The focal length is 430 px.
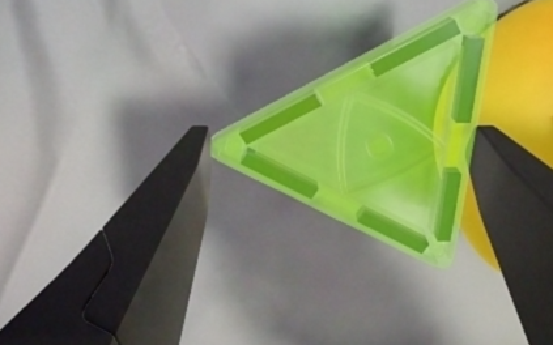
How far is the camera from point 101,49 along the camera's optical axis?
7.48 inches

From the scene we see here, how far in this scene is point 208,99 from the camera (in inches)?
7.90

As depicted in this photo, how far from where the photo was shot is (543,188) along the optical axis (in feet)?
0.27

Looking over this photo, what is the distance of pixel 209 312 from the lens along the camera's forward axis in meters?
0.27

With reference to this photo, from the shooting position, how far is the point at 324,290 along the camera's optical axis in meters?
0.26

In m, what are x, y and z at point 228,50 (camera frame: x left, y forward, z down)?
(0.022, 0.187, -0.058)

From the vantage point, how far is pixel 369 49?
0.599ft

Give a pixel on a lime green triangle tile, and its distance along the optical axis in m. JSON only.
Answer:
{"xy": [403, 131], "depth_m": 0.100}

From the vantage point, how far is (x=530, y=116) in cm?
15.0

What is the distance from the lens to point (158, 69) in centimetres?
19.4

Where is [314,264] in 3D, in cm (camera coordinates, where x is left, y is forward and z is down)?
(-2.2, 25.0, 4.5)

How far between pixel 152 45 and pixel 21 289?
176 millimetres

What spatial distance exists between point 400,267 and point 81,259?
205 mm
